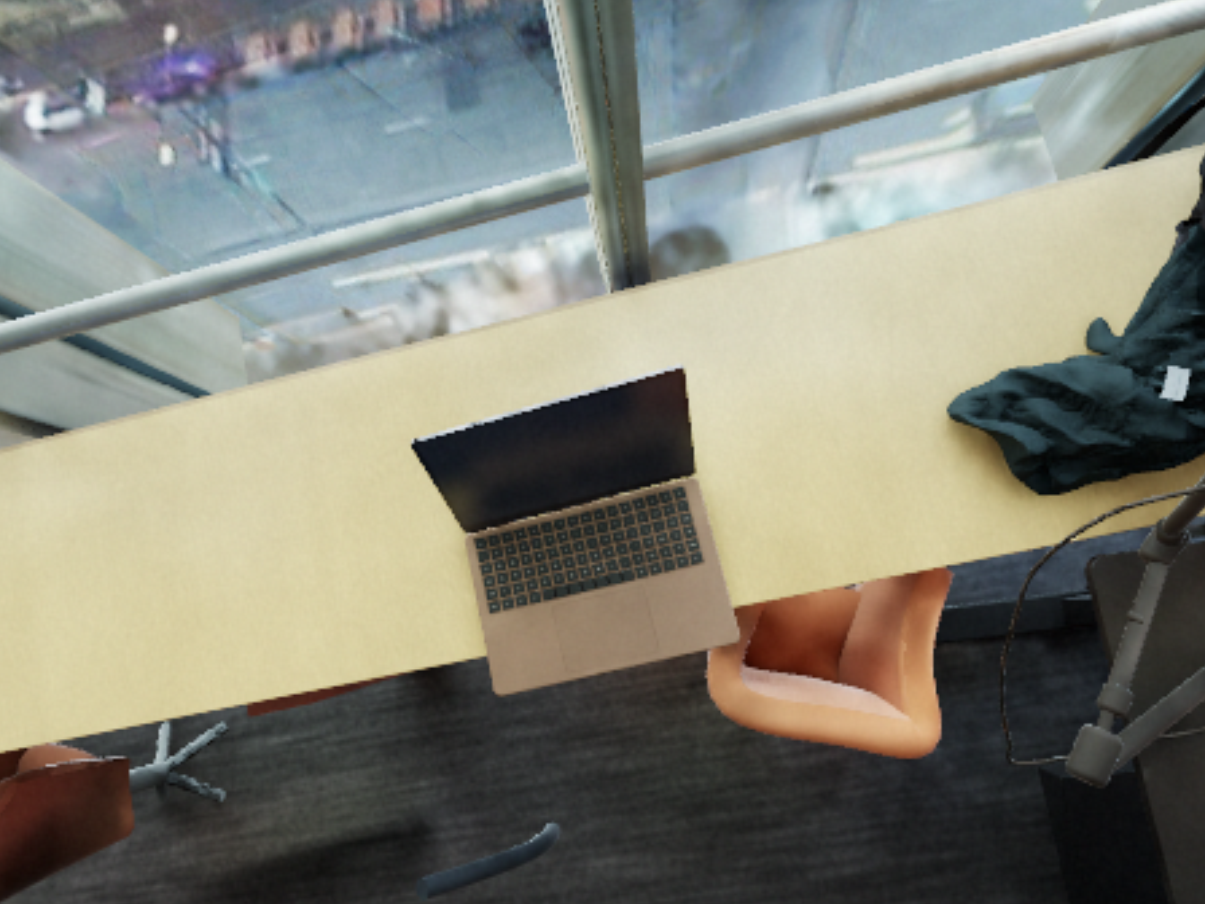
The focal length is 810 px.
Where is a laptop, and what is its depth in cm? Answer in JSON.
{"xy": [525, 466], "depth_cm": 101.1}
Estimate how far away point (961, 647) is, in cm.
168.1
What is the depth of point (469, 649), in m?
1.096
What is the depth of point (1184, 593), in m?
0.952
